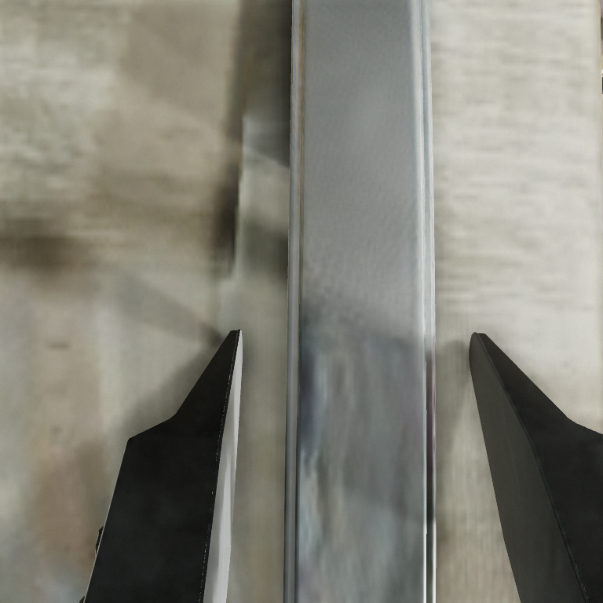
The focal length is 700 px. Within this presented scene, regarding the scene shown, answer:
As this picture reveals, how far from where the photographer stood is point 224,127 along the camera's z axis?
0.130 meters

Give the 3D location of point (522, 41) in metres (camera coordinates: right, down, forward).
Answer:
(0.041, -0.049, 0.131)

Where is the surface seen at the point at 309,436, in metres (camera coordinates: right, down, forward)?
(0.001, 0.020, 0.101)

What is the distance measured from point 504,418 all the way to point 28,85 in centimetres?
10.2

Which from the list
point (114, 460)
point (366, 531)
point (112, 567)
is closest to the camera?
point (112, 567)

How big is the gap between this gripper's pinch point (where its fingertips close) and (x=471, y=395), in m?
0.023

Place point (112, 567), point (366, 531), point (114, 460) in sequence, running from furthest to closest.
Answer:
1. point (114, 460)
2. point (366, 531)
3. point (112, 567)

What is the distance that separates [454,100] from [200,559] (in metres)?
0.093

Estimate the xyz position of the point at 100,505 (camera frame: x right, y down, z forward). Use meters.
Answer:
(-0.036, 0.037, 0.126)

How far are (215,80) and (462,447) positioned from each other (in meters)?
0.081

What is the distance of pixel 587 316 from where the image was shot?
0.421ft

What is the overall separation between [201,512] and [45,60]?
0.301 feet

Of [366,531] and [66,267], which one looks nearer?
[366,531]

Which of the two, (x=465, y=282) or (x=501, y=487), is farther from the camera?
(x=465, y=282)

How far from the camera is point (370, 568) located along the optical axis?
0.100 m

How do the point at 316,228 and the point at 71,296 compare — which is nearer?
the point at 316,228

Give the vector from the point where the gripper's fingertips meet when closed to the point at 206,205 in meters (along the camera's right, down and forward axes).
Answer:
(-0.027, -0.025, 0.002)

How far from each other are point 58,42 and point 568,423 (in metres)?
0.110

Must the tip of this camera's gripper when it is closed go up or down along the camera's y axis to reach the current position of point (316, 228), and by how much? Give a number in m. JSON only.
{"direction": "up", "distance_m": 0.018}

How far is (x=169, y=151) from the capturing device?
0.129 meters

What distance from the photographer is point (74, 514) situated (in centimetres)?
12.5

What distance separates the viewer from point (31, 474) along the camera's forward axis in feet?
0.413

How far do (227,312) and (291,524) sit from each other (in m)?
0.042

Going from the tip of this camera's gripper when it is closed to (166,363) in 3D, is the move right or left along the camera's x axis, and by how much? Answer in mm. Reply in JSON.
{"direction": "left", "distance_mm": 34}

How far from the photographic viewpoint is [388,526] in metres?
0.101

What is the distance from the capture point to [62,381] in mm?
127

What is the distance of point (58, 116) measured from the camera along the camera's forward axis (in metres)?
0.129
